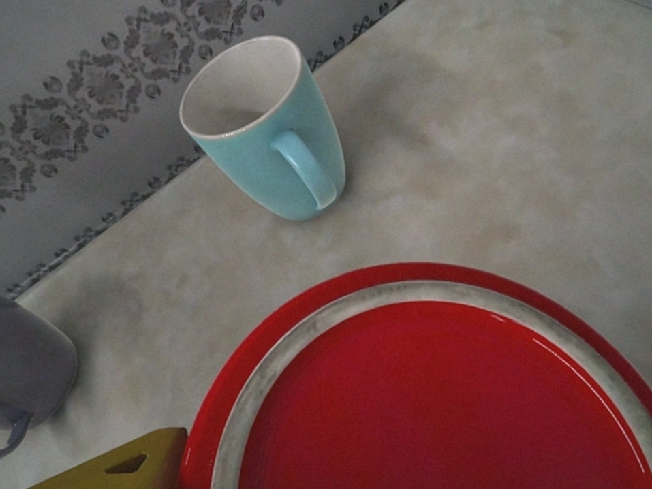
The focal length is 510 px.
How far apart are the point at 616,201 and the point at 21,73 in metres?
0.44

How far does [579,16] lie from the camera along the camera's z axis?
1.217 ft

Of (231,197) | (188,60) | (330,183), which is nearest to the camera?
(330,183)

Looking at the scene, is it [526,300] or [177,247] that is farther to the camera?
[177,247]

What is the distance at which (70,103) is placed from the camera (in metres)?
0.44

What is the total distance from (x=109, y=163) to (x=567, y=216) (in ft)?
1.31

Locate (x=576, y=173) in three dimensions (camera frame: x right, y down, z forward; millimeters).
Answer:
(148, -42, 307)

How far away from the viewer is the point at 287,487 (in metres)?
0.08

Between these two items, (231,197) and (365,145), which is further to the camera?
(231,197)

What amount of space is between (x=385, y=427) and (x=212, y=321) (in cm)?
28.6

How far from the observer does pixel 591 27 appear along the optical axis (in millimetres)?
361

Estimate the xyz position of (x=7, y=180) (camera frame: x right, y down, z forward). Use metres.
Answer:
(-0.282, -0.057, 0.452)

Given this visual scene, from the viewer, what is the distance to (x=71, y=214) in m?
0.50

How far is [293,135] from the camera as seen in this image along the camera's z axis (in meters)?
0.27

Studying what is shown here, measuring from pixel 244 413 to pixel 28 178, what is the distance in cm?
46.6

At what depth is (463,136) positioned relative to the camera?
0.35m

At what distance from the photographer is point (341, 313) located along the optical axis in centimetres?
8.8
